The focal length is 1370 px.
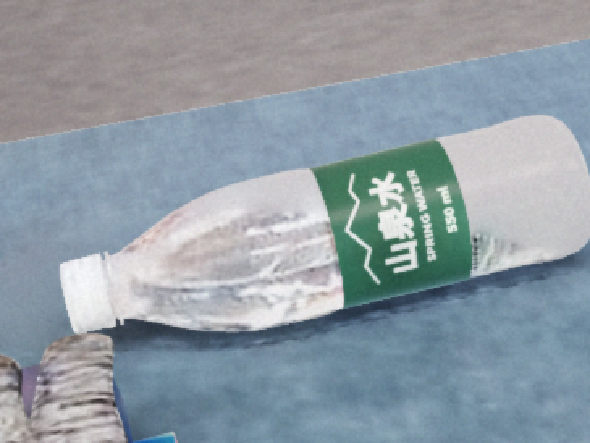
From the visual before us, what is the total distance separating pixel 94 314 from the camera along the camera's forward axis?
1.889 ft

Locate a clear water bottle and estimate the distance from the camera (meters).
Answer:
(338,212), 0.571 meters

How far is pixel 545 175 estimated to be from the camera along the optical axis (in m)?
0.579

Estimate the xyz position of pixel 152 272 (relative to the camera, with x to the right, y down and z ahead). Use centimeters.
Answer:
(-5.9, 2.1, 57.2)

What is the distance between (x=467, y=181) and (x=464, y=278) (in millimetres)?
46

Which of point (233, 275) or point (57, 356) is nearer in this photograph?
point (57, 356)

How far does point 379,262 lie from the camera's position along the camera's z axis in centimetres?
57.4

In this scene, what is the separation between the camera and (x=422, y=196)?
57.4cm

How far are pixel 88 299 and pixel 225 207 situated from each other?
69mm

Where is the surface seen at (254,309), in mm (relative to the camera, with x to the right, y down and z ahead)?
(-17, 37, 573)

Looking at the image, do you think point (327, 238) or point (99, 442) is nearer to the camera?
point (99, 442)

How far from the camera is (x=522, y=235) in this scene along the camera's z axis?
583 mm

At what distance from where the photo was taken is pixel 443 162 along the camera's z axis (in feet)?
1.907

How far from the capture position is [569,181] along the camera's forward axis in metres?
0.580

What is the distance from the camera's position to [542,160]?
0.580 m

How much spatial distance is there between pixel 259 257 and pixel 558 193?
0.426 feet

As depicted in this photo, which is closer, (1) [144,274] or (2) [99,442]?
(2) [99,442]

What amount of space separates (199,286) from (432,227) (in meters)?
0.100
